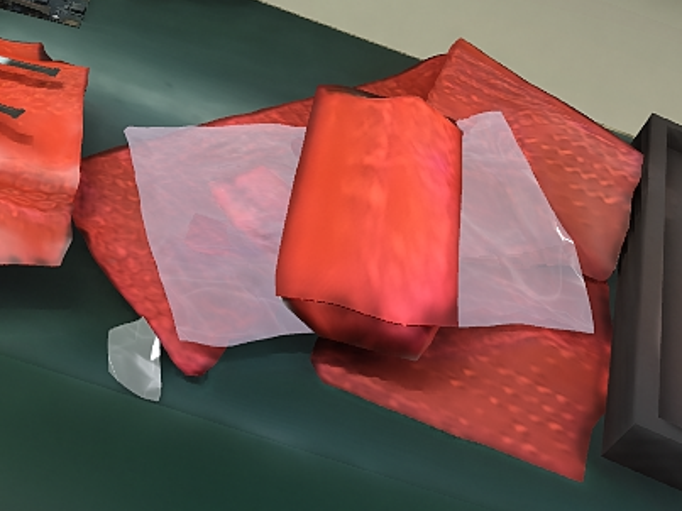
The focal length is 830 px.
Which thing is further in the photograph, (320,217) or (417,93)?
(417,93)

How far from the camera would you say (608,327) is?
1.571 feet

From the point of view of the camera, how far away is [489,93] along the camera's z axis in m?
0.553

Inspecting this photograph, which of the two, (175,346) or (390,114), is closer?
(175,346)

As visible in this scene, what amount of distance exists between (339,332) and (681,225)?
10.86 inches

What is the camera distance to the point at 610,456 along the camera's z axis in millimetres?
410

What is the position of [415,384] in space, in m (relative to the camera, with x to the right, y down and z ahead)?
(0.037, 0.064, 0.408)

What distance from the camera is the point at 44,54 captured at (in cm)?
46.9

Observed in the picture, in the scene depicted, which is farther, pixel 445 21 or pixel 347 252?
pixel 445 21

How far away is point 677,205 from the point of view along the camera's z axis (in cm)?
55.7

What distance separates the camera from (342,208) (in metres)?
0.425

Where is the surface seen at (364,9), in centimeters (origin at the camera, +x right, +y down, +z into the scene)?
(6.2, -64.9, 220.3)

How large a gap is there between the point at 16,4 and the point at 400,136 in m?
0.257

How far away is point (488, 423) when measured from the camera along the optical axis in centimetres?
40.4

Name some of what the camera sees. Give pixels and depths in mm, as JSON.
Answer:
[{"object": "clear plastic scrap", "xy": [132, 361], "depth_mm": 362}]

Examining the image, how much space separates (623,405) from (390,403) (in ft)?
0.392

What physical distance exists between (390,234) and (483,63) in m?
0.201

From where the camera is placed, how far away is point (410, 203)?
43.3cm
